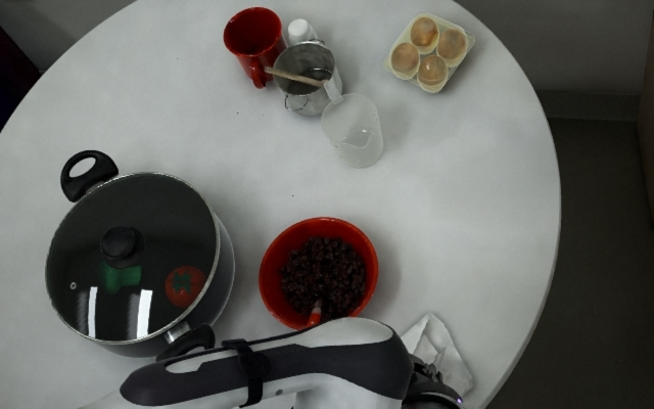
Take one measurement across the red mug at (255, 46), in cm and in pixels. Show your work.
Actual span ≈ 8.5 cm
Opposite edges: (237, 60), (282, 28)
Span in pixels = √((282 − 237)² + (60 − 28)²) = 55 px
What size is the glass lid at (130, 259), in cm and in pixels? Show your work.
Actual span ≈ 24.5 cm
Opposite edges: (65, 325), (199, 191)
Span in pixels = √((199 − 65)² + (325 − 191)²) = 190 px
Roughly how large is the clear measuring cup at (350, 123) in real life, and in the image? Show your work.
Actual span ≈ 10.7 cm
Opposite edges: (345, 94), (358, 167)
Span in pixels = √((358 − 345)² + (167 − 94)²) = 74 px
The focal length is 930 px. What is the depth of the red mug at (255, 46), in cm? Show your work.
Distance = focal length × actual span / span in pixels = 930 × 8.5 / 55 = 143.7 cm
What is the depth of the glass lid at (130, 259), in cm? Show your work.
Distance = focal length × actual span / span in pixels = 930 × 24.5 / 190 = 119.9 cm
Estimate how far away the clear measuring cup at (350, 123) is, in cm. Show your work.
Distance = focal length × actual span / span in pixels = 930 × 10.7 / 74 = 134.5 cm
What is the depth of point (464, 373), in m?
1.173
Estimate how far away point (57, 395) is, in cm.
129.1
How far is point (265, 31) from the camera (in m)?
1.451
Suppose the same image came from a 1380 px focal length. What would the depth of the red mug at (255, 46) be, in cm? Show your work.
Distance = focal length × actual span / span in pixels = 1380 × 8.5 / 55 = 213.3 cm
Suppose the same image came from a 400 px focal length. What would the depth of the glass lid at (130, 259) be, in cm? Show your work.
Distance = focal length × actual span / span in pixels = 400 × 24.5 / 190 = 51.6 cm
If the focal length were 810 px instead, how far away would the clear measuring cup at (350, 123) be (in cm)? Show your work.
Distance = focal length × actual span / span in pixels = 810 × 10.7 / 74 = 117.1 cm
